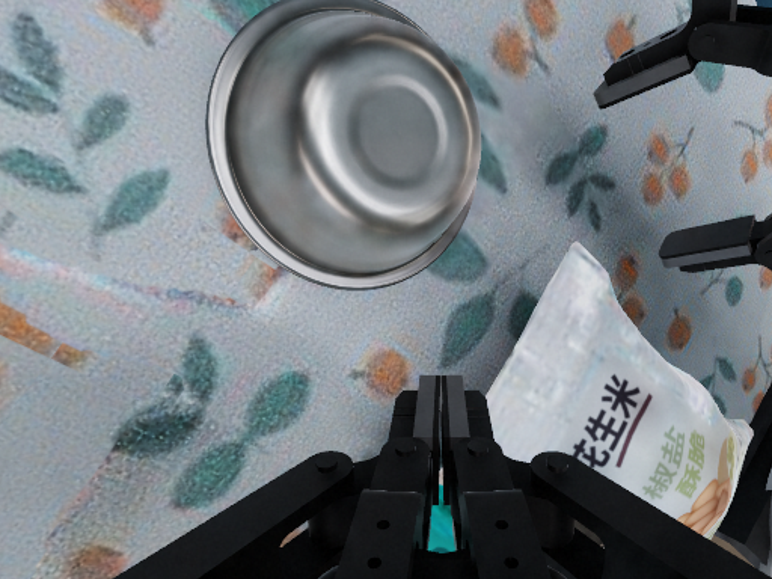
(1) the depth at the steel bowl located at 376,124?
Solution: around 0.21 m
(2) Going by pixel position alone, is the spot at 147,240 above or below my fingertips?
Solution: above
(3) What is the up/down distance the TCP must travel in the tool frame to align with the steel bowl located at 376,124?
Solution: 0.08 m up
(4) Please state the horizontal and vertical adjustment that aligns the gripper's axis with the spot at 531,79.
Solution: 0.05 m to the right; 0.10 m up
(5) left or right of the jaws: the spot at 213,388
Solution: left
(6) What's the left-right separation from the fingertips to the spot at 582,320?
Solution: 0.06 m to the right
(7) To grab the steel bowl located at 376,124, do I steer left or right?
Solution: left
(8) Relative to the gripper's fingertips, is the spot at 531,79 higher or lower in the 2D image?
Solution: higher
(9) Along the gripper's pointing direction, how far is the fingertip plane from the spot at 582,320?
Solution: around 0.08 m
